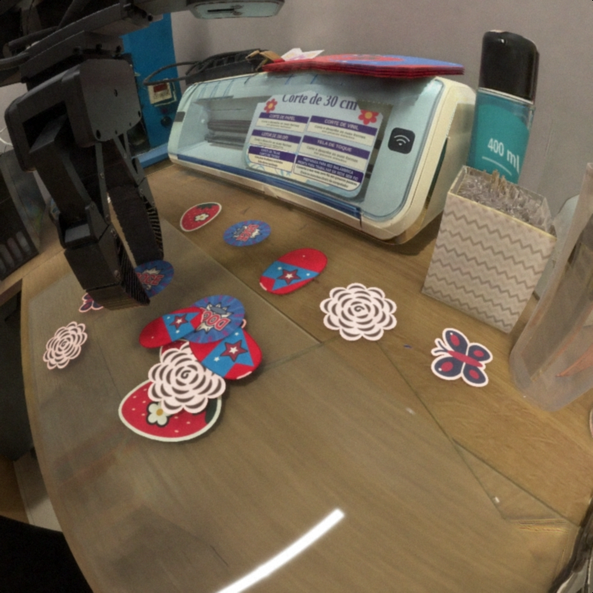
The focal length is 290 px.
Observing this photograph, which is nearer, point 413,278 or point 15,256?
point 413,278

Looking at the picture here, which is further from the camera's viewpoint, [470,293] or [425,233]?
[425,233]

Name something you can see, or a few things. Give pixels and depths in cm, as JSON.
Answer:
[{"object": "patterned white box", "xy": [470, 253], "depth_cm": 17.2}]

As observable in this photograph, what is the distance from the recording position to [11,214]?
0.264 m

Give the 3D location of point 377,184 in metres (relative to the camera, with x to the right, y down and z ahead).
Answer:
(0.070, -0.096, 0.229)

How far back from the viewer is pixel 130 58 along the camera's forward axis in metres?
0.382

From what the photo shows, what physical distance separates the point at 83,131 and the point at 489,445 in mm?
275

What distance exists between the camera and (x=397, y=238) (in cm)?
23.9

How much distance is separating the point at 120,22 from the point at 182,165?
425 millimetres

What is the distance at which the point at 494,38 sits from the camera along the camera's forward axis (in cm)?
12.5

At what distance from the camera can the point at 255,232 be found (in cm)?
29.6

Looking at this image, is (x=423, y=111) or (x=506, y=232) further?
(x=423, y=111)

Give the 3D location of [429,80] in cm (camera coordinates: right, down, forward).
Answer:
(11.7, -19.0, 18.5)

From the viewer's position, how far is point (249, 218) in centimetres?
32.2

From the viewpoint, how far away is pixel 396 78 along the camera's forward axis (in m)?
0.201

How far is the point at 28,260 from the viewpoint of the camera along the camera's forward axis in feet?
1.030

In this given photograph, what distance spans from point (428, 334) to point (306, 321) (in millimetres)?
90

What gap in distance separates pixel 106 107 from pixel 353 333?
0.208 meters
